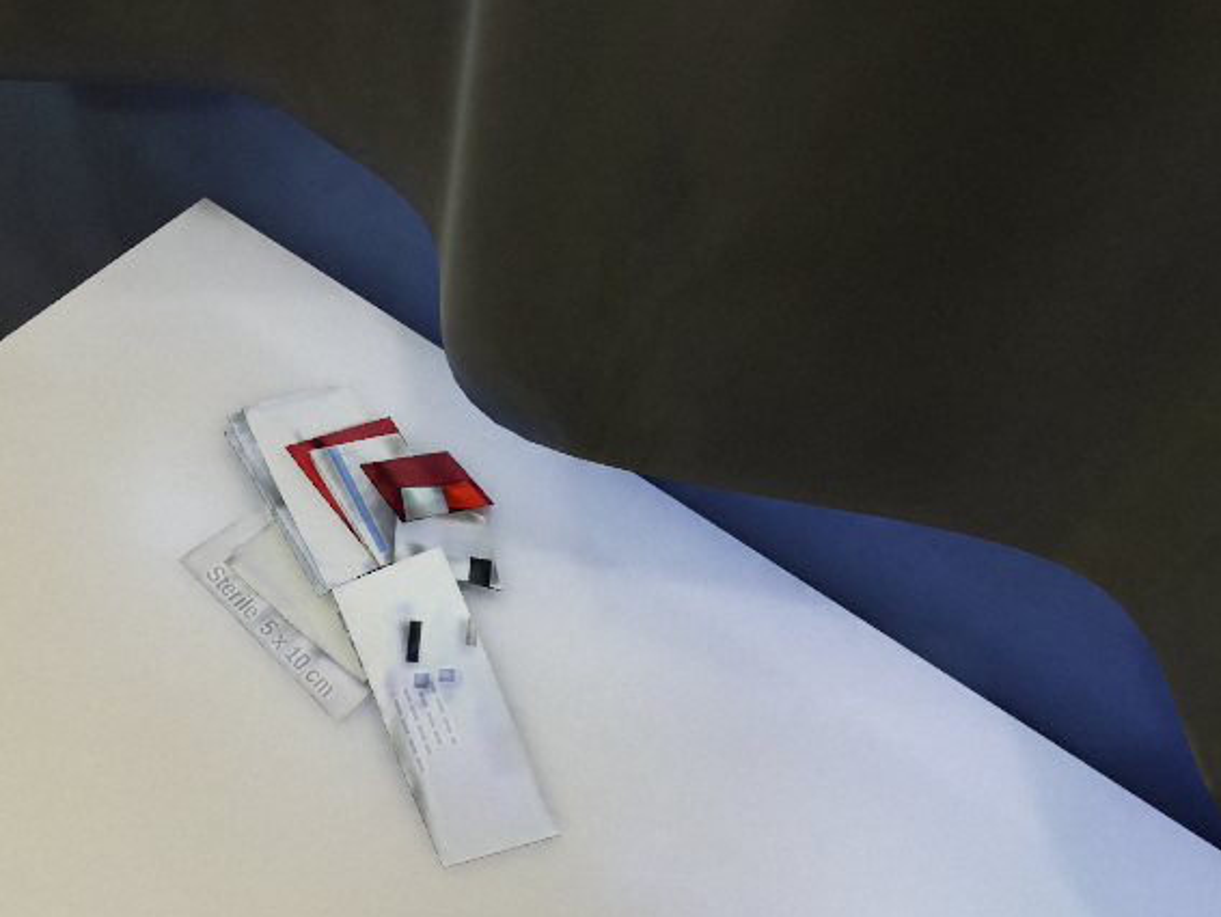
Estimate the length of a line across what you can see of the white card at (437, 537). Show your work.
Actual span ≈ 4.7 cm
Endpoints: (394, 526), (493, 553)
Span in pixels = √((493 - 394)² + (553 - 526)²) = 103 px
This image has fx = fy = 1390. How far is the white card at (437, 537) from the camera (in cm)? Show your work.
Depth = focal length × actual span / span in pixels = 1390 × 4.7 / 103 = 63.4 cm
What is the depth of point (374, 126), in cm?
57.4
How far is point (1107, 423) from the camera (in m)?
0.449
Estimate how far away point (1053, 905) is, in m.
0.564
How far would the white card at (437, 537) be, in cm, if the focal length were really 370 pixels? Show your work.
Depth = focal length × actual span / span in pixels = 370 × 4.7 / 103 = 16.9 cm
